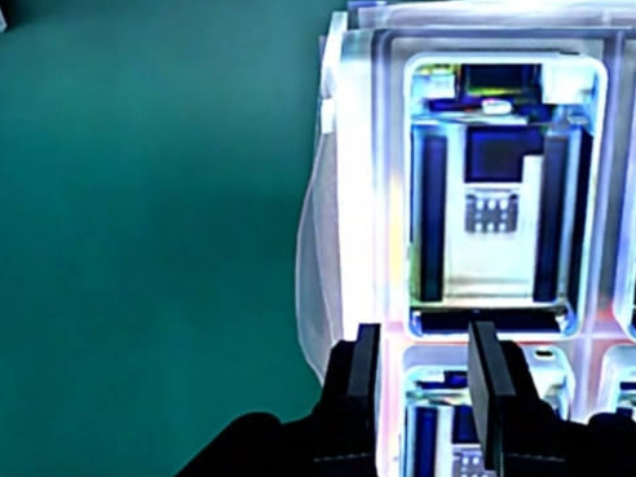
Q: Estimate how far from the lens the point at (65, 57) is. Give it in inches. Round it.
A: 11 in.
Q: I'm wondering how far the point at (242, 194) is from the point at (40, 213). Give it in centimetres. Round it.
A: 9 cm.
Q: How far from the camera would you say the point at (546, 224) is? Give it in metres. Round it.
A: 0.25 m.
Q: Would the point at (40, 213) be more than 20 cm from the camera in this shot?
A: Yes.
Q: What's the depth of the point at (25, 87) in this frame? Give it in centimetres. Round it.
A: 28 cm.
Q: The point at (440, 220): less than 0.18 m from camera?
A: No.
